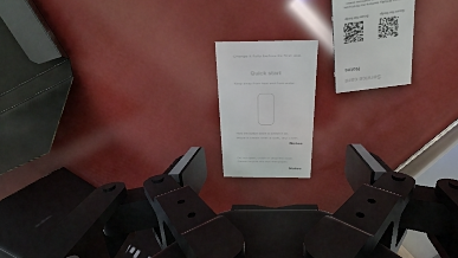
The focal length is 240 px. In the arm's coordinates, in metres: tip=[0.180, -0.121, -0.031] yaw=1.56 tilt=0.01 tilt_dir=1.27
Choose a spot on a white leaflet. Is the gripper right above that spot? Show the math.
White leaflet: pixel (277, 131)
Spot straight below the gripper: (273, 137)
Gap right in the image ≈ 0.003 m
Gap up in the image ≈ 0.004 m
Image right, in the arm's axes = (cos(yaw), sin(yaw)) = (cos(1.56), sin(1.56)) = (0.011, 1.000)
Image up, in the arm's axes = (-sin(yaw), cos(yaw)) = (-1.000, 0.011)
Move = gap right × image right + gap up × image up = 0.003 × (0.011, 1.000) + 0.004 × (-1.000, 0.011) = (-0.004, 0.003) m
New position = tip + move = (0.180, -0.121) + (-0.004, 0.003) = (0.176, -0.118) m
Distance to move = √((-0.004)² + 0.003²) = 0.005 m
Lined up (within 0.02 m)? 0.005 < 0.02, so yes
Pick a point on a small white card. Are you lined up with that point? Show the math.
Small white card: pixel (359, 24)
Spot straight below the gripper: (273, 137)
Gap right in the image ≈ 0.057 m
Gap up in the image ≈ 0.078 m
Image right, in the arm's axes = (cos(yaw), sin(yaw)) = (cos(1.56), sin(1.56)) = (0.011, 1.000)
Image up, in the arm's axes = (-sin(yaw), cos(yaw)) = (-1.000, 0.011)
Move = gap right × image right + gap up × image up = 0.057 × (0.011, 1.000) + 0.078 × (-1.000, 0.011) = (-0.077, 0.058) m
New position = tip + move = (0.180, -0.121) + (-0.077, 0.058) = (0.103, -0.063) m
Distance to move = √((-0.077)² + 0.058²) = 0.096 m
Lined up (within 0.02 m)? 0.096 ≥ 0.02, so no
